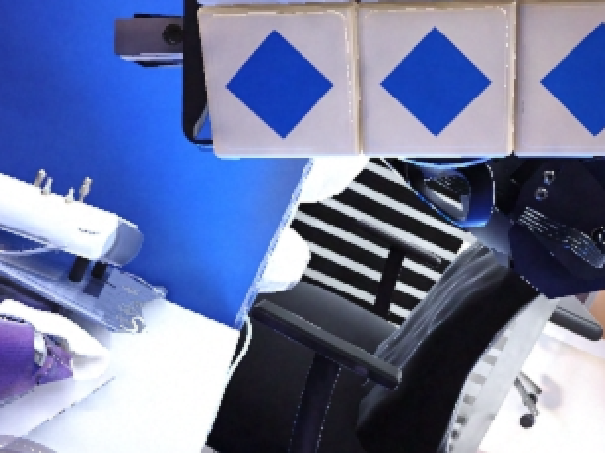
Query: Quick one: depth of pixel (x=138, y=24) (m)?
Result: 0.204 metres
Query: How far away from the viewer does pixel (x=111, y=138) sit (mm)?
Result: 780 millimetres
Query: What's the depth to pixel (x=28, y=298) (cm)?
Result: 60.4 centimetres
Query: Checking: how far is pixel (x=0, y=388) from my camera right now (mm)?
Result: 497 millimetres
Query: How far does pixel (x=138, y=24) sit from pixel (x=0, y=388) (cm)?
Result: 35.9 centimetres
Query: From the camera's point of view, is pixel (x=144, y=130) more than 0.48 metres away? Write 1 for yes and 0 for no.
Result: 1
